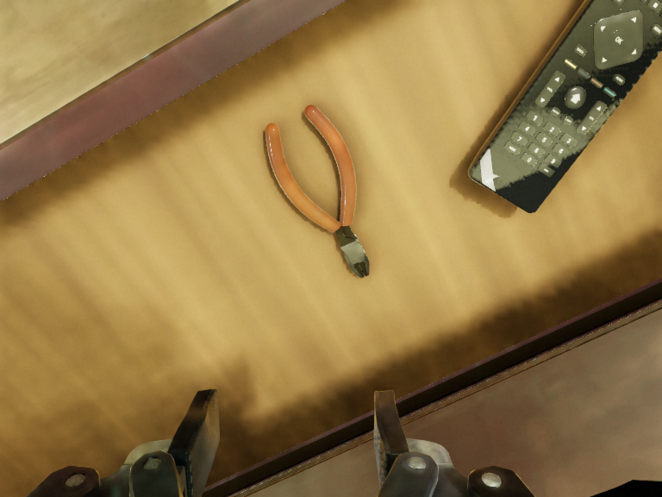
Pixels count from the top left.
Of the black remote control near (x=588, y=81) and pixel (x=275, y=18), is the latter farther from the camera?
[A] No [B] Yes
[A]
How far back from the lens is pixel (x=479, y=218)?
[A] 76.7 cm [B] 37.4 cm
[B]
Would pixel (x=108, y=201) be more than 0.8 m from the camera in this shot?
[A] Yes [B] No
[B]
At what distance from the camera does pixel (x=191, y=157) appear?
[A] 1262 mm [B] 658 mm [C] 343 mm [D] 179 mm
[C]
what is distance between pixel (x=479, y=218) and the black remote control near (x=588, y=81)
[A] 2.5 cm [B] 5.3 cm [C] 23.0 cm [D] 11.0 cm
[D]
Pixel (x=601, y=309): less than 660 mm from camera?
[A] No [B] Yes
[B]
